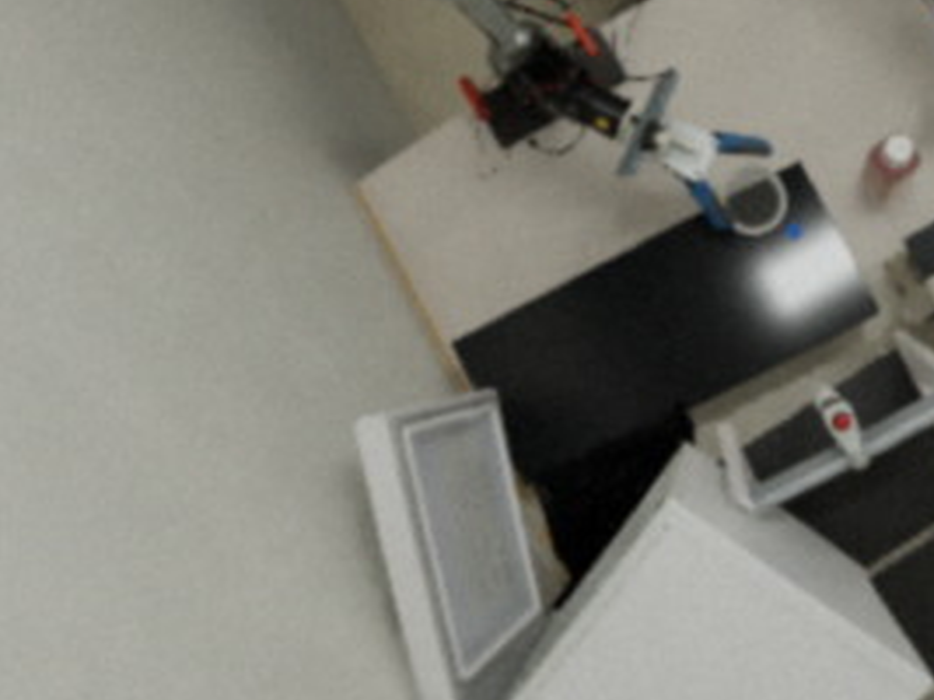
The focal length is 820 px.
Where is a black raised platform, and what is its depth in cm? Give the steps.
Location: (771, 306)
Endpoints: (626, 251), (704, 401)
Size in the image = √((704 - 626)² + (401 - 251)²) = 169 px
Physical size ≈ 23.6 cm
Depth = focal length × physical size / size in the image = 820 × 23.6 / 169 = 114.5 cm
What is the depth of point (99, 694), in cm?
43.5
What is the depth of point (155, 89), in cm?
95.8
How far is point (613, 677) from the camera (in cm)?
69.5
